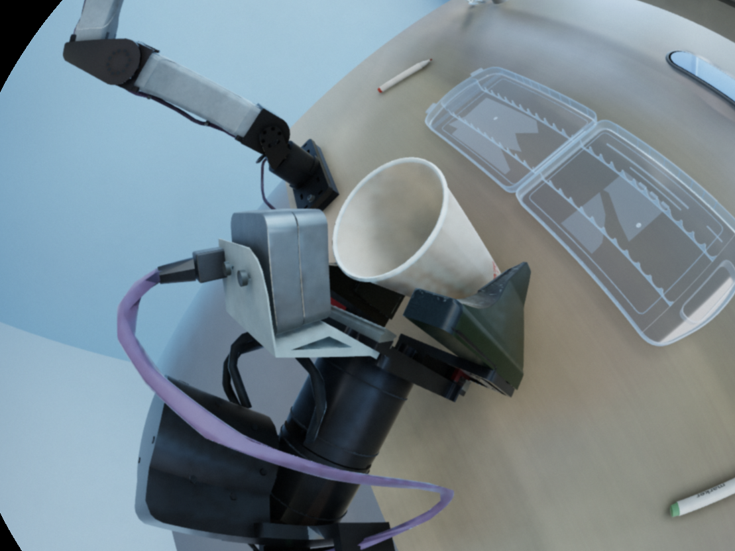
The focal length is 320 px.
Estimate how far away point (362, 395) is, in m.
0.15
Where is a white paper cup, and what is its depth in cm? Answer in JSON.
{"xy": [410, 250], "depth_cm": 23.9}
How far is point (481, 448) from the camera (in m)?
0.25
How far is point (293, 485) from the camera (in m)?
0.14
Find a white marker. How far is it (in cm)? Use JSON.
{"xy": [681, 506], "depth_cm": 13.9}
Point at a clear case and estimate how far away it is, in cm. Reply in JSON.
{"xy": [678, 236], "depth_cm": 20.2}
